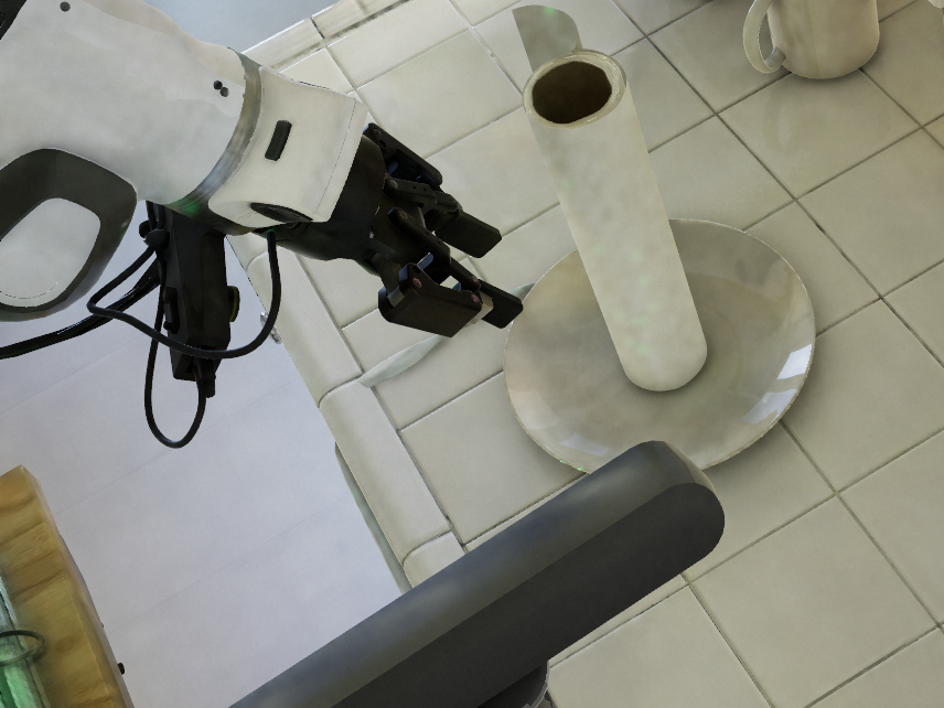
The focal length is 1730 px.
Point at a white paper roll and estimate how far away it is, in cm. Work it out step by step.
Pixel: (654, 303)
Endpoints: (562, 208), (656, 180)
Apparent span = sqrt((656 - 562)**2 + (208 - 180)**2) = 98 px
Actual span ~ 5.9 cm
Distance from the camera = focal length * actual span / apparent span = 1730 * 5.9 / 98 = 104.2 cm
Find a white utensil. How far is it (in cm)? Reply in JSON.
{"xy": [411, 358], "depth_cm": 126.2}
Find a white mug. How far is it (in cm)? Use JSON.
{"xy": [821, 27], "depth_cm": 129.0}
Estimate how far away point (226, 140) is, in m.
0.86
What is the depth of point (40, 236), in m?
0.83
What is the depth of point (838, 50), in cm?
131.0
